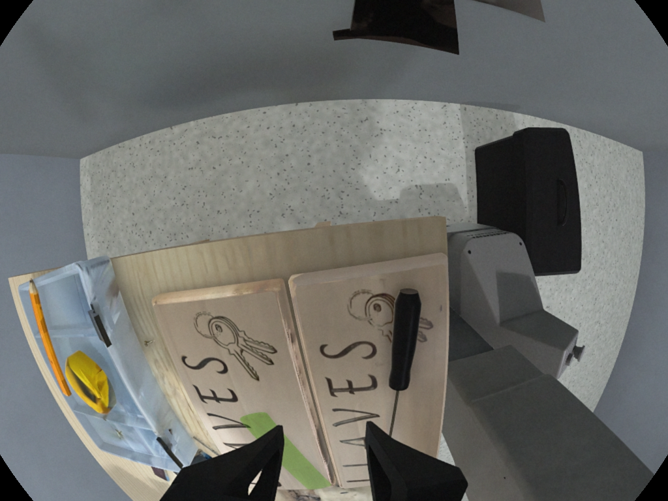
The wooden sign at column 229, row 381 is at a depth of 22 centimeters.
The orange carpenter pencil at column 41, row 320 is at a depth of 18 centimeters.
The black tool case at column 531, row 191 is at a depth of 64 centimeters.
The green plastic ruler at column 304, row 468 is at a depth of 24 centimeters.
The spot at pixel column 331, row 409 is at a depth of 22 centimeters.
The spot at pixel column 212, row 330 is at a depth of 21 centimeters.
